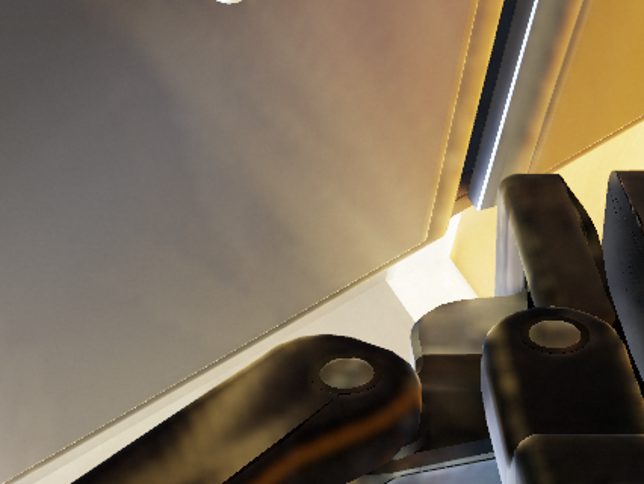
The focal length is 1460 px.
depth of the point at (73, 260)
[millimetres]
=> roughly 344 mm
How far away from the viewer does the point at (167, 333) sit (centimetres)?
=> roughly 41.4 cm
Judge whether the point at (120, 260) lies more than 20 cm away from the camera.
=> yep
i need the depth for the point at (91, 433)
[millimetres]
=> roughly 447 mm
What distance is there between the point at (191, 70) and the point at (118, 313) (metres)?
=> roughly 0.101 m
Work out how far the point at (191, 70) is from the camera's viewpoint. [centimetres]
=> roughly 30.4 cm
